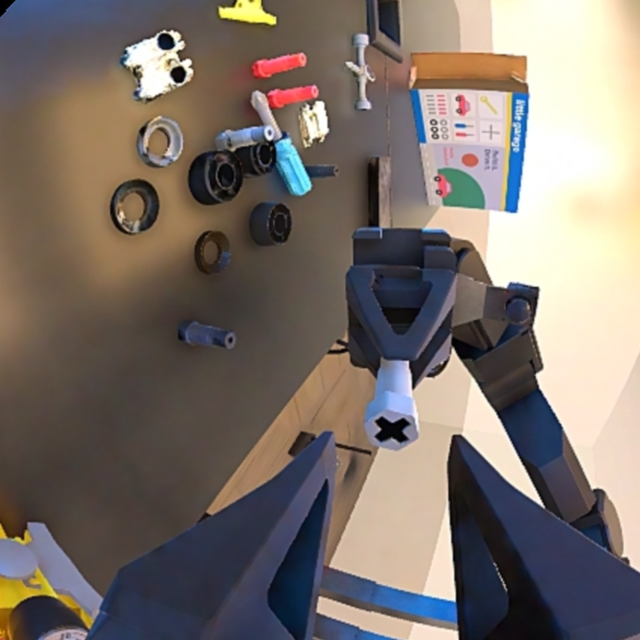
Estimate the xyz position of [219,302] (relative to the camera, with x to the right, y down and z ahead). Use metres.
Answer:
(-0.095, -0.017, 0.319)

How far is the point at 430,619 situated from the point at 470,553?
57.4 centimetres

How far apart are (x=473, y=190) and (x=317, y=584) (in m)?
1.131

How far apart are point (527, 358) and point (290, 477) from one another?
0.450 metres

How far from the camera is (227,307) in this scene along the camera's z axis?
1.079ft

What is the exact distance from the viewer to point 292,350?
44.8 cm

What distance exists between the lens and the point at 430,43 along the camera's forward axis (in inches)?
35.20

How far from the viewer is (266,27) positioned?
0.282m

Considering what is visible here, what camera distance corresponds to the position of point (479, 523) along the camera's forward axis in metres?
0.059

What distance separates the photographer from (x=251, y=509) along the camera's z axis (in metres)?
0.058

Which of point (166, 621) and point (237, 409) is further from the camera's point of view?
point (237, 409)

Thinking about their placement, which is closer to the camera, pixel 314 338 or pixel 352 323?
pixel 352 323

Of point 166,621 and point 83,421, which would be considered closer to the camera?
point 166,621

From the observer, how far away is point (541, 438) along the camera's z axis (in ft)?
1.421

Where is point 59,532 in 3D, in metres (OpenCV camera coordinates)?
(-0.192, 0.138, 0.166)

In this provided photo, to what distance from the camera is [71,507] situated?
0.179 m

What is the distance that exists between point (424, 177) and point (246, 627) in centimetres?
114.5
